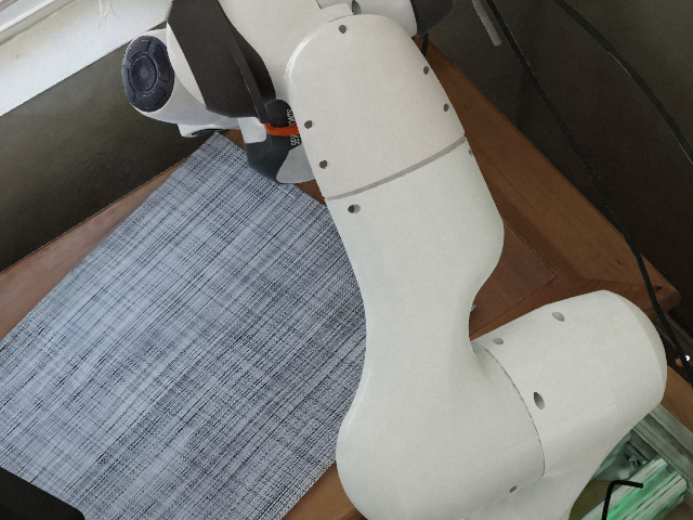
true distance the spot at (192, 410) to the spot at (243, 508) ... 0.12m
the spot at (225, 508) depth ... 2.28m
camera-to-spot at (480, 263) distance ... 1.72m
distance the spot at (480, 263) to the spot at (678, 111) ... 1.09m
